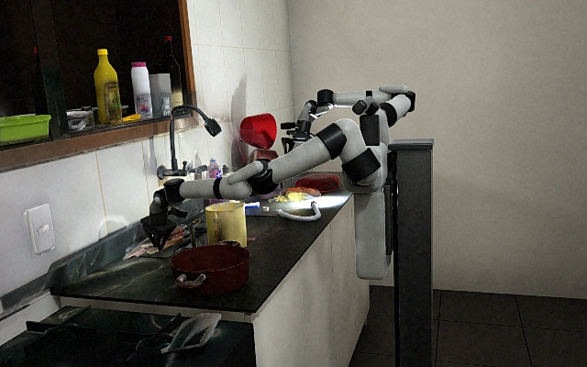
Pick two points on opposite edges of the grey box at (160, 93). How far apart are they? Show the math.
Real size ≈ 20.5 cm
Edge pixels: (158, 64), (162, 116)
Apparent size = √((162 − 158)² + (116 − 64)²) = 52 px
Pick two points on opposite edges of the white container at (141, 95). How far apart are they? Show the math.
Real size ≈ 20.4 cm
Edge pixels: (138, 62), (144, 118)
Apparent size = √((144 − 138)² + (118 − 62)²) = 56 px
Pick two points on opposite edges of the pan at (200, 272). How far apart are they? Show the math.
Real size ≈ 20.2 cm
Edge pixels: (174, 279), (250, 261)
Apparent size = √((250 − 174)² + (279 − 261)²) = 78 px
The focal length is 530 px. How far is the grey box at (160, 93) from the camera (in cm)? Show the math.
Distance from the camera = focal length × real size / apparent size = 530 × 20.5 / 52 = 208.9 cm
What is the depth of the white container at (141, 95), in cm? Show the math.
Distance from the camera = focal length × real size / apparent size = 530 × 20.4 / 56 = 193.1 cm
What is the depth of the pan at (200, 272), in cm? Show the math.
Distance from the camera = focal length × real size / apparent size = 530 × 20.2 / 78 = 137.3 cm
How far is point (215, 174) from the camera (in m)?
2.228
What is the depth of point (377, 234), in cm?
158.5
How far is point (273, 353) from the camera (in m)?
1.465
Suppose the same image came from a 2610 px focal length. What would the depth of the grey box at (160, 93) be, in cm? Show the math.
Distance from the camera = focal length × real size / apparent size = 2610 × 20.5 / 52 = 1028.9 cm
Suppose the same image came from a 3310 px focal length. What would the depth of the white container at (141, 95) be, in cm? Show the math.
Distance from the camera = focal length × real size / apparent size = 3310 × 20.4 / 56 = 1205.8 cm
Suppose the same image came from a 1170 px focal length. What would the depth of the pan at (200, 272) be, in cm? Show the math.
Distance from the camera = focal length × real size / apparent size = 1170 × 20.2 / 78 = 303.0 cm
